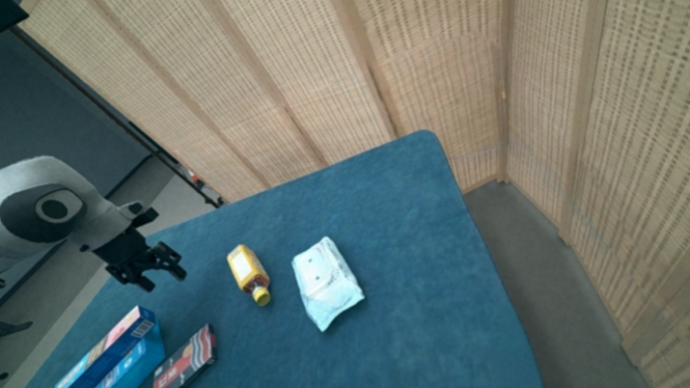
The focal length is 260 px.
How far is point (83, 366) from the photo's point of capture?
1.982 feet

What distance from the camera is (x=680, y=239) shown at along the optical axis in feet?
1.60

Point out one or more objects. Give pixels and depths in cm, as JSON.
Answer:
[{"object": "yellow tea bottle", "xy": [242, 267], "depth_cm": 65.3}, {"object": "wet wipes pack", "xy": [324, 287], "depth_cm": 48.8}, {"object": "cookie box", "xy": [125, 382], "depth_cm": 60.4}, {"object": "lamp stand", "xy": [3, 12], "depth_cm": 93.9}]

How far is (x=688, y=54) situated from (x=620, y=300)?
2.457ft

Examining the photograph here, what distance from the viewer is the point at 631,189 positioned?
1.939 feet

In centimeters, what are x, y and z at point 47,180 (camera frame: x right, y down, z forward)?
(-48.8, -2.4, 43.8)

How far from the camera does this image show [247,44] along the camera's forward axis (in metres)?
1.09

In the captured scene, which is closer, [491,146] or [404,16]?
[404,16]

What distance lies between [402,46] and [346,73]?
23.4cm

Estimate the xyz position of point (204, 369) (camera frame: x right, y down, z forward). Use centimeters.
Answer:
(-29.9, 37.4, 56.3)

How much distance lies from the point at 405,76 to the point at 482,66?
1.110 feet

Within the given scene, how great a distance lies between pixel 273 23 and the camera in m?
0.98

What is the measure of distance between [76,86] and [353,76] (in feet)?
3.79

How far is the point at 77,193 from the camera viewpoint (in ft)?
1.54

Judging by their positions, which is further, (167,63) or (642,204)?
(167,63)

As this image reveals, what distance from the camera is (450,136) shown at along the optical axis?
1224 millimetres

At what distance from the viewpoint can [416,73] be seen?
40.13 inches

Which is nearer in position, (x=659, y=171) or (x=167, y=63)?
(x=659, y=171)
